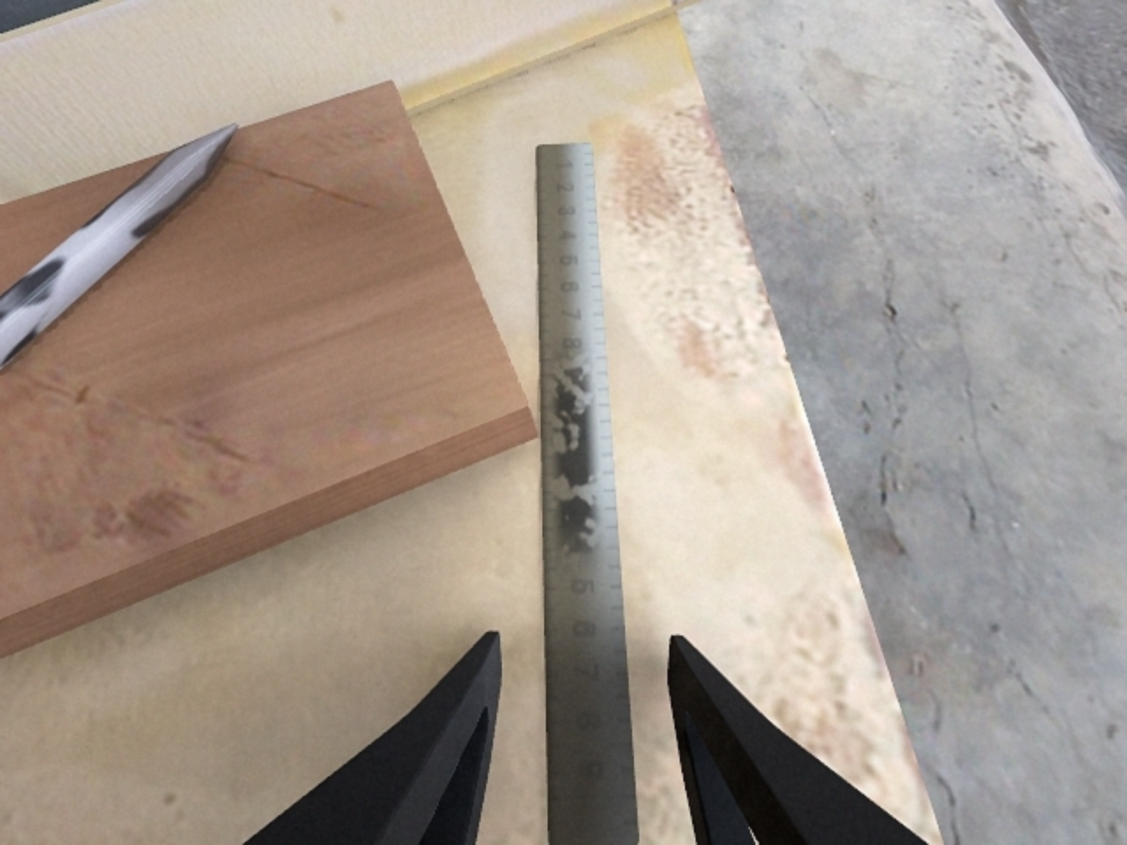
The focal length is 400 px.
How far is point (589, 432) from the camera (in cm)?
11.6
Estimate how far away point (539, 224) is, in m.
0.136
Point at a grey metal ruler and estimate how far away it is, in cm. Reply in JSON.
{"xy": [576, 349], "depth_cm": 12.3}
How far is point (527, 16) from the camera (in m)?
0.147
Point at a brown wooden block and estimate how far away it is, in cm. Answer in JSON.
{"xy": [263, 358], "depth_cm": 9.2}
